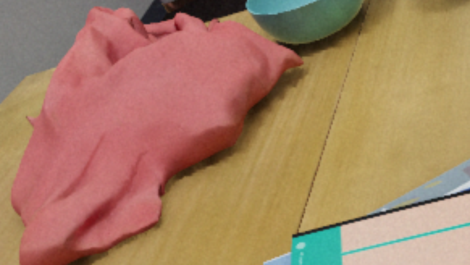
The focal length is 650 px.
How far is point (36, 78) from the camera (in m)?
1.317
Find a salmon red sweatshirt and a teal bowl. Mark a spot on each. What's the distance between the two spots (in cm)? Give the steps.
Salmon red sweatshirt: pixel (115, 128), depth ≈ 78.5 cm
Teal bowl: pixel (310, 7), depth ≈ 82.7 cm
Gap in the image plane ≈ 28.6 cm
Depth gap = 82.7 - 78.5 = 4.2 cm
Distance = √(gap in the image plane² + depth gap²) = √(28.6² + 4.2²) = 28.9 cm
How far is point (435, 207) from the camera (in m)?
0.519
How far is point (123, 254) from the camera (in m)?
0.699
